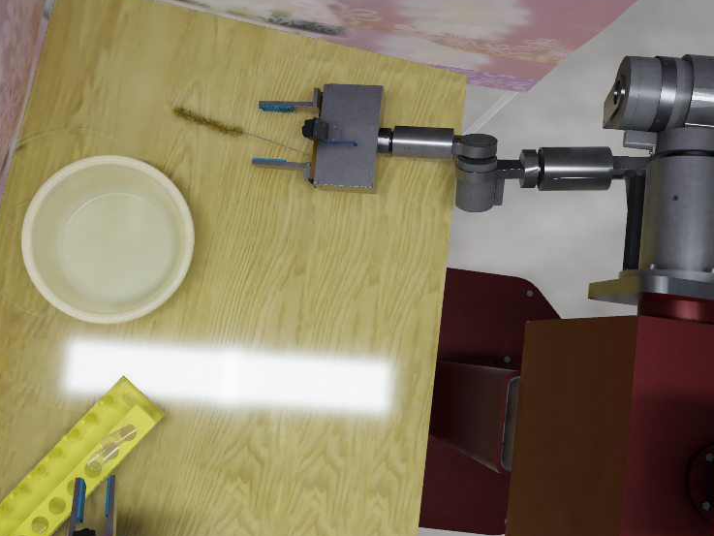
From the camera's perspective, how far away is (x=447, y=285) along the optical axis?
1641 mm

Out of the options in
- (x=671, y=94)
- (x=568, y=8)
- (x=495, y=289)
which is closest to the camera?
(x=671, y=94)

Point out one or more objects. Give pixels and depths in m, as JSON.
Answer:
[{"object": "cream bowl", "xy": [79, 223], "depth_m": 1.143}]

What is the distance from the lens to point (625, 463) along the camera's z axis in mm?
693

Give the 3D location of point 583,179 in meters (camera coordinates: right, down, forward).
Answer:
(0.302, -0.118, 1.092)

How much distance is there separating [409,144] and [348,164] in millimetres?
87

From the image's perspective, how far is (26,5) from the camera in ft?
3.670

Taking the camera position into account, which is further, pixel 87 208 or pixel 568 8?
pixel 87 208

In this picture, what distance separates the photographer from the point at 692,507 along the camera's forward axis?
0.695 metres

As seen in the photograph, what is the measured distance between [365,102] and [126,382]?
514 millimetres

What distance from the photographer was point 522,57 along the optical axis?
124.6 cm

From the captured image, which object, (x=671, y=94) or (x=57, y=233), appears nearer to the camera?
(x=671, y=94)

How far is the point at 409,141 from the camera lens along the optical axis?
1.095 metres

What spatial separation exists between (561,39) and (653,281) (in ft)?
1.760

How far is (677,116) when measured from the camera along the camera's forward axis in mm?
795

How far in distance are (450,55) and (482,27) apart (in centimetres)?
13.5

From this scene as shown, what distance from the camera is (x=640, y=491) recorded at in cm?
69.1

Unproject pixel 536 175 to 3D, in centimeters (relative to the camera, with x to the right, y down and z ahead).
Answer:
(24.0, -12.4, 109.5)
